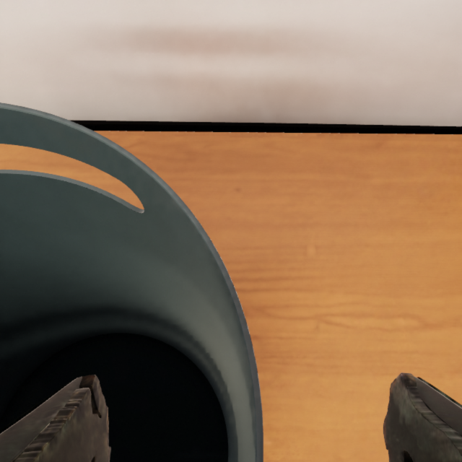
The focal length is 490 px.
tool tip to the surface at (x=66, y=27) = 42.4 centimeters
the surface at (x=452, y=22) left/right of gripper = right
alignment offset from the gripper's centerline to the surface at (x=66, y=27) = 14.8 centimeters left and 6.2 centimeters up
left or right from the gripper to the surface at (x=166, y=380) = left
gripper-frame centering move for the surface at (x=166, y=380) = 5.6 centimeters left and 20.4 centimeters down
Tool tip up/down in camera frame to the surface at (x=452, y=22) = up
